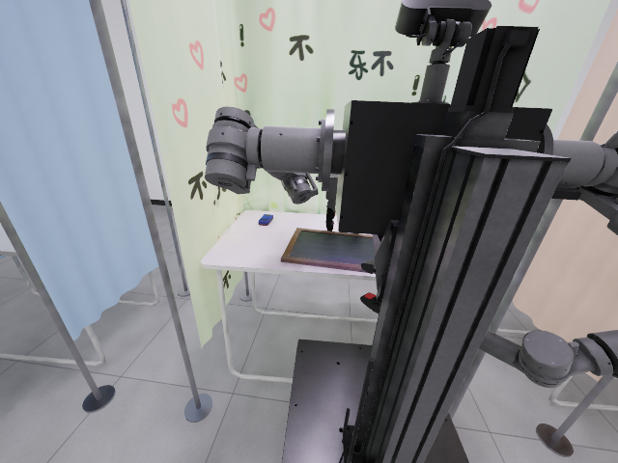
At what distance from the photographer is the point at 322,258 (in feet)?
3.129

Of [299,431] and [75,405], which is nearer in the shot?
[299,431]

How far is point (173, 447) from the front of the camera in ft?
3.260

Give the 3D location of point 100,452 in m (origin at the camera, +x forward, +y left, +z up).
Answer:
(0.968, 0.834, -0.888)

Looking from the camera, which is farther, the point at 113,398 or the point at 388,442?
the point at 113,398

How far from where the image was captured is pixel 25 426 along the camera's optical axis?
1.036 metres

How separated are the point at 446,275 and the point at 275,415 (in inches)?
46.72

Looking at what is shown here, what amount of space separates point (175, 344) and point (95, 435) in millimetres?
467

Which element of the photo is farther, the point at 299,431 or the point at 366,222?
the point at 299,431

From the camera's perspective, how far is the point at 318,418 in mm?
748

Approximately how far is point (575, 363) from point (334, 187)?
0.809 metres

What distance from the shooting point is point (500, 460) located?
3.272 feet

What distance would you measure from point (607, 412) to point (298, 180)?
6.160 ft

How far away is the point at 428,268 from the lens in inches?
13.46

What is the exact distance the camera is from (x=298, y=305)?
1.778 meters

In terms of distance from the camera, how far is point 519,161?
0.776 ft

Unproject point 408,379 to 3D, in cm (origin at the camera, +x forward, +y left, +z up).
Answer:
(38.3, -15.8, -23.5)

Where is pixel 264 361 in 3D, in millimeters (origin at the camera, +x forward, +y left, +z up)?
(1359, 253, -731)

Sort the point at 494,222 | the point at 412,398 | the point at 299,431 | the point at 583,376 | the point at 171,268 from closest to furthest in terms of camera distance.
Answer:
the point at 494,222, the point at 412,398, the point at 299,431, the point at 583,376, the point at 171,268

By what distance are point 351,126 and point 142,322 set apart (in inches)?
71.34

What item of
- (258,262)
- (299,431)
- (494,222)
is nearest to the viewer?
(494,222)

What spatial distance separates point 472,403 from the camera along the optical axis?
1197 mm

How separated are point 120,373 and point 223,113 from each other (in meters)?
1.487
